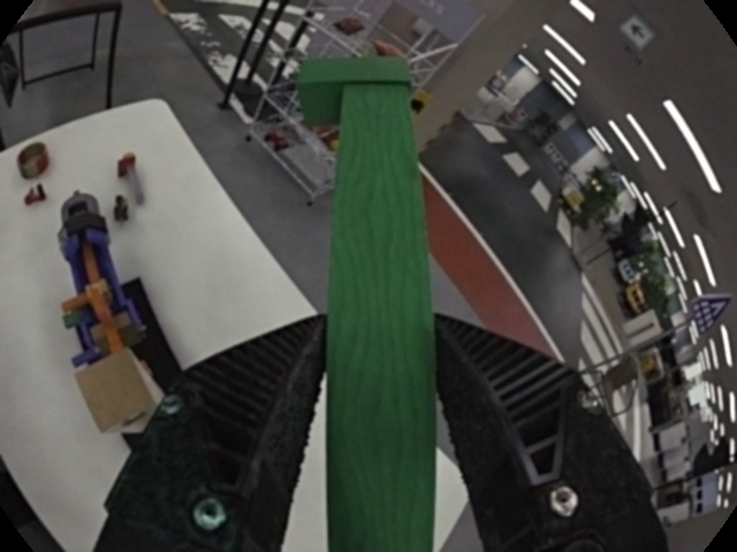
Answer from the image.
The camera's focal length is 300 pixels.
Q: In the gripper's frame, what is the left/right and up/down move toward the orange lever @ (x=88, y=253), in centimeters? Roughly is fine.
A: left by 34 cm, then down by 2 cm
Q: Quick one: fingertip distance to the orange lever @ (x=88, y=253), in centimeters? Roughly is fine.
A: ~38 cm
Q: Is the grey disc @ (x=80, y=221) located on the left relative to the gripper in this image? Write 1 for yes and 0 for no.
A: 1
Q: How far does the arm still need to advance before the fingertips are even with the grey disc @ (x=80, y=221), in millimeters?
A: ~151 mm
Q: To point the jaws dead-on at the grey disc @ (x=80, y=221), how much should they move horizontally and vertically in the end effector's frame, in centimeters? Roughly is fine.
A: left by 34 cm, then up by 2 cm
